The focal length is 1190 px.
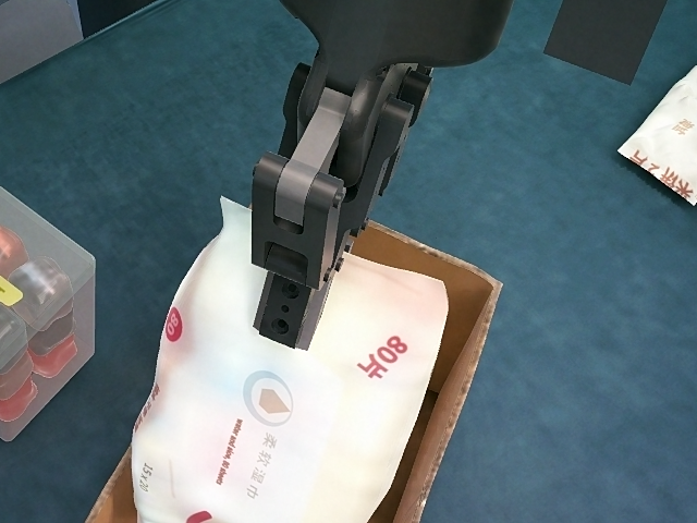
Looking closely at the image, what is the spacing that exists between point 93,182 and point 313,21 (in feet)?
1.527

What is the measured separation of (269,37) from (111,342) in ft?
0.853

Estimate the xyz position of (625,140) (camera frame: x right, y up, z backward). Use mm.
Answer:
(196, 86, -839)

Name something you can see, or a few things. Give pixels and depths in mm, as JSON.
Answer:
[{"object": "clear plastic box", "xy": [32, 384], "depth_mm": 663}]

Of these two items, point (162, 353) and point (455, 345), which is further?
point (455, 345)

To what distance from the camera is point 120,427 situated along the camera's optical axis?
706mm

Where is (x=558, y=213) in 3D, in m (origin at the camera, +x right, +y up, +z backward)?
(0.142, 0.033, -0.805)

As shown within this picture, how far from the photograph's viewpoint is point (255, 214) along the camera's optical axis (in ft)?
1.178

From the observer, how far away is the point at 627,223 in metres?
0.805

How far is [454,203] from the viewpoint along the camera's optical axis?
0.801 meters

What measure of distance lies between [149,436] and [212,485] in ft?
0.105

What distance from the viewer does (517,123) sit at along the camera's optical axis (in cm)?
83.7

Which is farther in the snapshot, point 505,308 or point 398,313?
point 505,308

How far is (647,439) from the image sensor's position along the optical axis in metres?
0.732

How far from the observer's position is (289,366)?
434 mm

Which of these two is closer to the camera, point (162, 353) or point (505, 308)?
point (162, 353)

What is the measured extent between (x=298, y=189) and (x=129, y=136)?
486 millimetres

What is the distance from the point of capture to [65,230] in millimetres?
765
